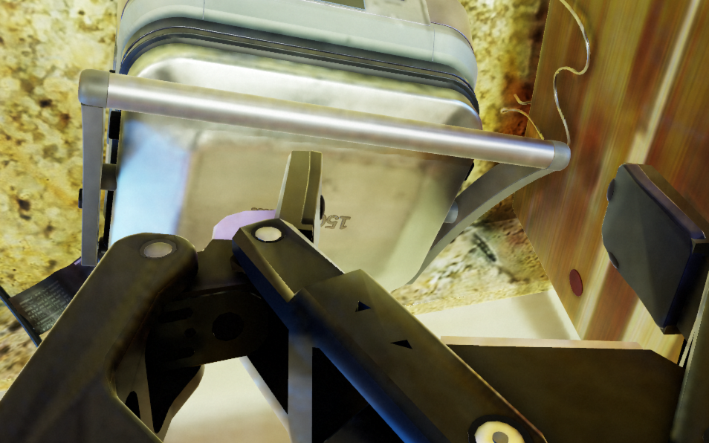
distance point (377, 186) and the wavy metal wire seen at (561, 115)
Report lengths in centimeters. Close to 18.8 centimeters.
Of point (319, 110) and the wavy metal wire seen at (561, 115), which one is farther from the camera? It's the wavy metal wire seen at (561, 115).
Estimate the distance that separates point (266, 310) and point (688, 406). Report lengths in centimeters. ~6.5 centimeters
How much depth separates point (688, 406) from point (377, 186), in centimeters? Point (377, 186) is 46.4 centimeters farther back.
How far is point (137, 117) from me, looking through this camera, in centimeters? Estimated at 47.9 centimeters.
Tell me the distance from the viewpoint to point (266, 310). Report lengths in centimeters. Around 11.6 centimeters.
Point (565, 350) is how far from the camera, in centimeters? Somewhere near 9.9 centimeters.
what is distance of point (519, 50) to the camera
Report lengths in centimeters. 66.5 centimeters, roughly.
